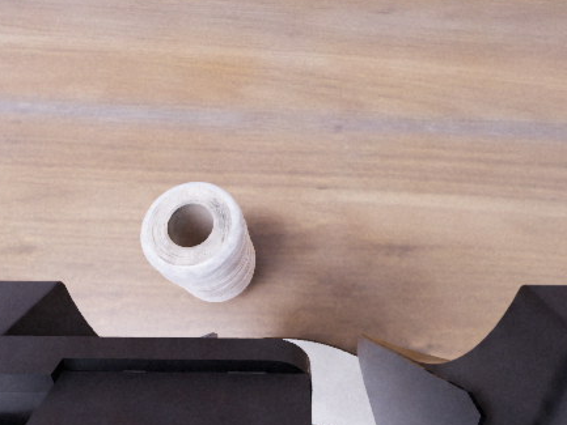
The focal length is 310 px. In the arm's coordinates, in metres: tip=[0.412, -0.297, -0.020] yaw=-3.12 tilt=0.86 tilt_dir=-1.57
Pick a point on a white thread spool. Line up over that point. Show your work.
White thread spool: pixel (207, 222)
Going straight down, the gripper lands at: (284, 340)
Error right in the image ≈ -0.047 m
Error up in the image ≈ 0.060 m
Image right, in the arm's axes = (cos(yaw), sin(yaw)) = (cos(-3.12), sin(-3.12)) = (-1.000, -0.022)
Image up, in the arm's axes = (-sin(yaw), cos(yaw)) = (0.022, -1.000)
Move = error right × image right + error up × image up = -0.047 × (-1.000, -0.022) + 0.060 × (0.022, -1.000) = (0.048, -0.059) m
Goal = tip + move = (0.412, -0.297) + (0.048, -0.059) = (0.460, -0.356) m
Length of the move = √(0.048² + (-0.059)²) = 0.076 m
Lined up already (within 0.02 m)? 0.076 ≥ 0.02, so no
